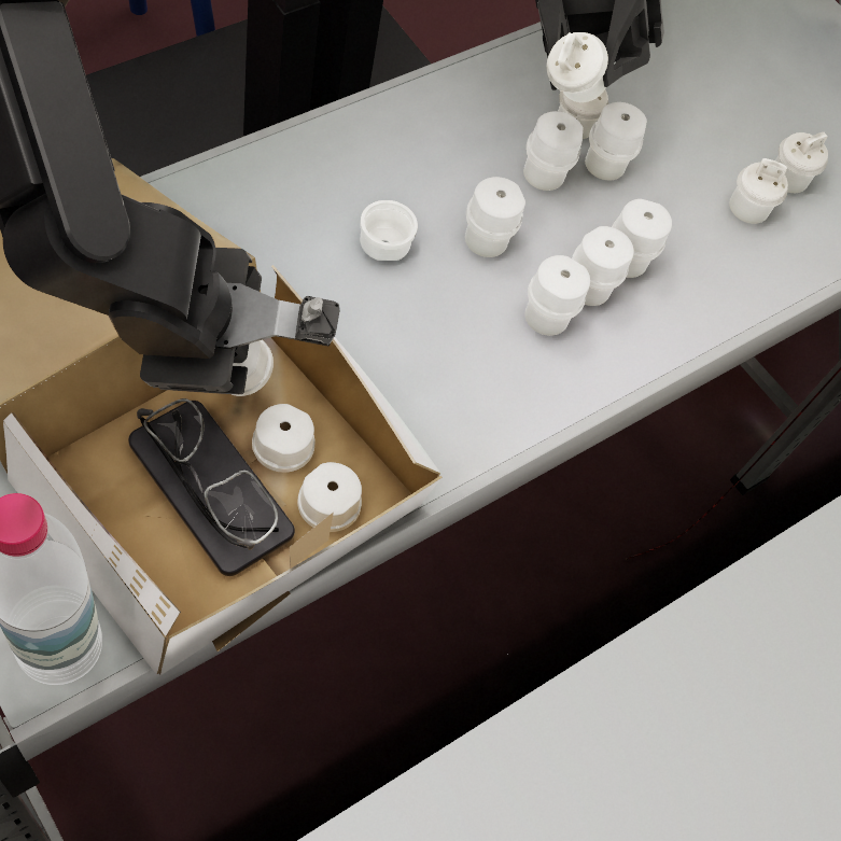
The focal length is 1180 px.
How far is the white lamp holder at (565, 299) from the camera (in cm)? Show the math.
Physical size ≈ 5.3 cm
Edge pixels: (543, 315), (575, 261)
Size in pixels = √((575 - 543)² + (315 - 261)²) = 63 px
Depth = focal length × physical size / size in pixels = 1180 × 5.3 / 63 = 99.3 cm
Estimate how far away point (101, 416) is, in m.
0.939
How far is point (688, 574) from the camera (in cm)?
179.4
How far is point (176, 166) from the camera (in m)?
1.076
